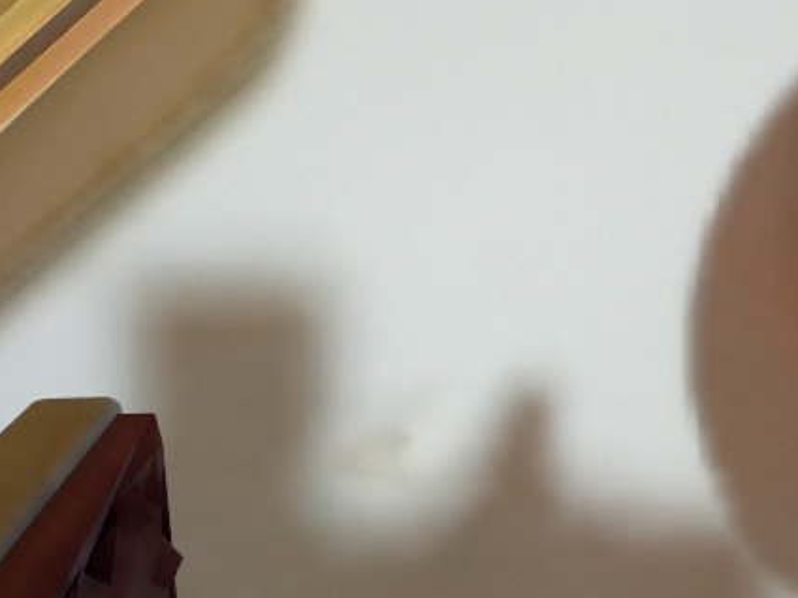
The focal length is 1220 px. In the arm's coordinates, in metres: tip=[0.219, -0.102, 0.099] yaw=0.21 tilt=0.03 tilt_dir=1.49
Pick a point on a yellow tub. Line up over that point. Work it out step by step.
Yellow tub: pixel (53, 61)
Where the gripper would land: (511, 160)
Gap right in the picture ≈ -0.049 m
Gap up in the picture ≈ 0.024 m
Picture right, in the arm's axes = (cos(yaw), sin(yaw)) = (cos(0.21), sin(0.21)) = (0.978, 0.208)
Picture up, in the arm's axes = (-sin(yaw), cos(yaw)) = (-0.208, 0.978)
Move = gap right × picture right + gap up × picture up = -0.049 × (0.978, 0.208) + 0.024 × (-0.208, 0.978) = (-0.053, 0.013) m
Target = tip + move = (0.219, -0.102) + (-0.053, 0.013) = (0.166, -0.089) m
Length of the move = √((-0.053)² + 0.013²) = 0.055 m
Lined up before moving (within 0.02 m)? 0.055 ≥ 0.02, so no
